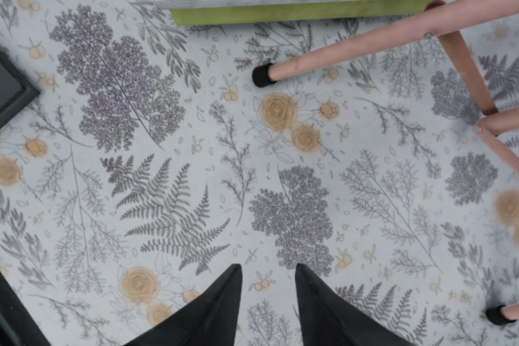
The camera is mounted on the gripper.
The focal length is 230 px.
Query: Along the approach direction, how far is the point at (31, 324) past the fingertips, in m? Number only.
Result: 0.027
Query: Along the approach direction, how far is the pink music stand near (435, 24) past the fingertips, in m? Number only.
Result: 0.089
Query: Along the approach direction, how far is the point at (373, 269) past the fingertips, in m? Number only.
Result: 0.073
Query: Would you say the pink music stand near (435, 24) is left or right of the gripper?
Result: right
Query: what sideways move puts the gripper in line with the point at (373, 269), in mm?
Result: 118 to the right
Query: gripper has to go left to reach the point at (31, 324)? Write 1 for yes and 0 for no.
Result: 1
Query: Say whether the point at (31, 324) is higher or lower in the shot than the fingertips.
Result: lower
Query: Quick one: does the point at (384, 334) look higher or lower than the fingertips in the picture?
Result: lower
